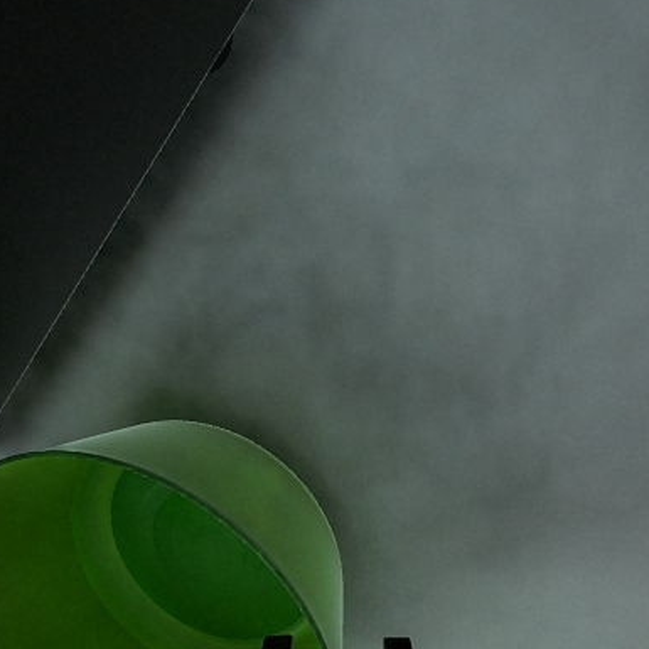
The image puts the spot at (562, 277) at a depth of 10.1cm.
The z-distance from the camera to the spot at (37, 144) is 7.3cm.
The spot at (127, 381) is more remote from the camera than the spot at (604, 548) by 3.3cm.
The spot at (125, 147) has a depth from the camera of 8.8cm.
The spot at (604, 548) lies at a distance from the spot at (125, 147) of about 15.6cm.
